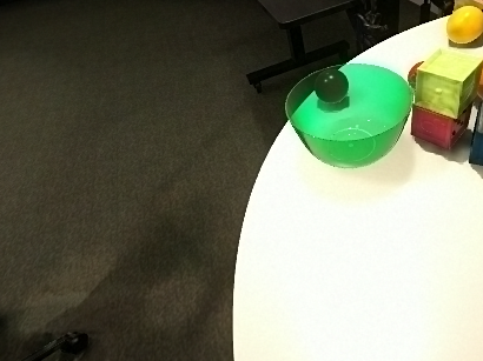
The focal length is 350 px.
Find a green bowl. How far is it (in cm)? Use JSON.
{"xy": [324, 120], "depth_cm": 50.3}
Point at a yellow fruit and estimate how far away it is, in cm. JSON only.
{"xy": [474, 20], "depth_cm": 56.8}
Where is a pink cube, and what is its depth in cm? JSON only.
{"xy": [451, 129], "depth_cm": 42.1}
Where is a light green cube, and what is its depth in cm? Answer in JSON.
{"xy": [443, 82], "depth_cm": 39.4}
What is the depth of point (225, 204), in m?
1.408
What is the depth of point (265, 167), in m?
0.482
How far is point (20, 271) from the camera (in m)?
1.355
